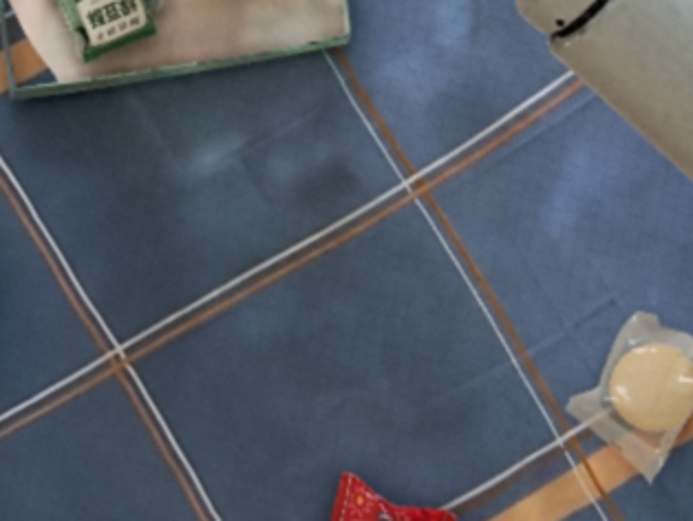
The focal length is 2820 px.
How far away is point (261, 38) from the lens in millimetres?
1927

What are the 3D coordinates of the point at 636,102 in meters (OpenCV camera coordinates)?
(0.154, -0.084, 1.498)

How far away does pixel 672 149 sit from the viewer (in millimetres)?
1514

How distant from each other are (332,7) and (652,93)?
1.570 ft

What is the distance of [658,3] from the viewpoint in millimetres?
1481

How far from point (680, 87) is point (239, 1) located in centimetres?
51.6

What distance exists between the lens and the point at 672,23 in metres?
1.48

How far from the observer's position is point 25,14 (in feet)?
6.33

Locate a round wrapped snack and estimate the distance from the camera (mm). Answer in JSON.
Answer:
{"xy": [669, 365], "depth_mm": 1861}

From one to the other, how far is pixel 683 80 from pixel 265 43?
19.69 inches

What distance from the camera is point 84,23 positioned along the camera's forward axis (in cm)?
188.6

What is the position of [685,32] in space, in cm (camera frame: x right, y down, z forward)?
(17.8, -12.0, 148.6)

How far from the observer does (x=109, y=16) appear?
1.88 m

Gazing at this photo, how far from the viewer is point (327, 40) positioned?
189.8cm
